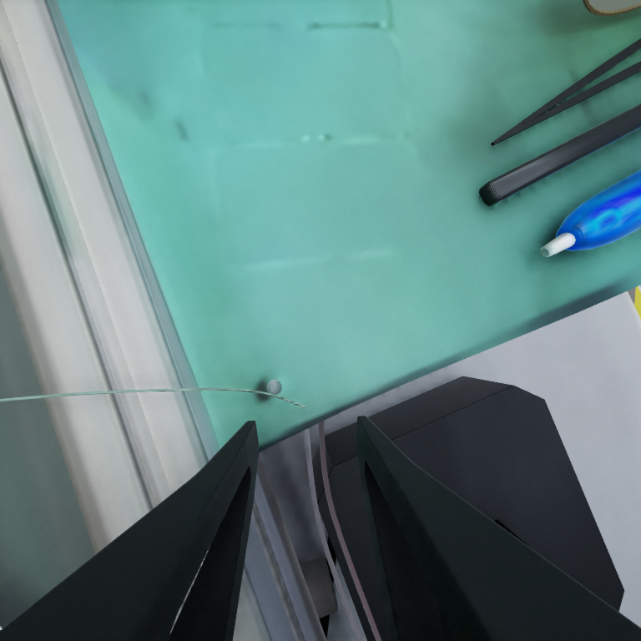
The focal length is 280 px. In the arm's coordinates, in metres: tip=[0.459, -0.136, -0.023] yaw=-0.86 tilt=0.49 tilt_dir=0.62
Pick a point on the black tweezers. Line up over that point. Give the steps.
Black tweezers: at (590, 93)
Going straight down, the gripper lands at: (304, 410)
Gap right in the image ≈ 0.177 m
Gap up in the image ≈ 0.178 m
Image right, in the arm's axes = (cos(yaw), sin(yaw)) = (cos(-0.86), sin(-0.86)) = (0.652, -0.758)
Image up, in the arm's axes = (-sin(yaw), cos(yaw)) = (0.758, 0.652)
Move = gap right · image right + gap up · image up = 0.177 · (0.652, -0.758) + 0.178 · (0.758, 0.652) = (0.250, -0.018) m
Goal = tip + move = (0.459, -0.136) + (0.250, -0.018) = (0.709, -0.154) m
Length of the move = √(0.250² + (-0.018)²) = 0.251 m
Already lined up (within 0.02 m)? 0.251 ≥ 0.02, so no
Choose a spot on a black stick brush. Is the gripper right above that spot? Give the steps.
Black stick brush: at (579, 143)
Going straight down, the gripper lands at: (304, 410)
Gap right in the image ≈ 0.158 m
Gap up in the image ≈ 0.140 m
Image right, in the arm's axes = (cos(yaw), sin(yaw)) = (cos(-0.86), sin(-0.86)) = (0.652, -0.758)
Image up, in the arm's axes = (-sin(yaw), cos(yaw)) = (0.758, 0.652)
Move = gap right · image right + gap up · image up = 0.158 · (0.652, -0.758) + 0.140 · (0.758, 0.652) = (0.209, -0.028) m
Goal = tip + move = (0.459, -0.136) + (0.209, -0.028) = (0.668, -0.164) m
Length of the move = √(0.209² + (-0.028)²) = 0.211 m
Lined up (within 0.02 m)? 0.211 ≥ 0.02, so no
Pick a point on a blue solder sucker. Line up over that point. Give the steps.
Blue solder sucker: at (594, 221)
Going straight down, the gripper lands at: (304, 410)
Gap right in the image ≈ 0.143 m
Gap up in the image ≈ 0.088 m
Image right, in the arm's axes = (cos(yaw), sin(yaw)) = (cos(-0.86), sin(-0.86)) = (0.652, -0.758)
Image up, in the arm's axes = (-sin(yaw), cos(yaw)) = (0.758, 0.652)
Move = gap right · image right + gap up · image up = 0.143 · (0.652, -0.758) + 0.088 · (0.758, 0.652) = (0.160, -0.051) m
Goal = tip + move = (0.459, -0.136) + (0.160, -0.051) = (0.619, -0.187) m
Length of the move = √(0.160² + (-0.051)²) = 0.168 m
Already lined up (within 0.02 m)? 0.168 ≥ 0.02, so no
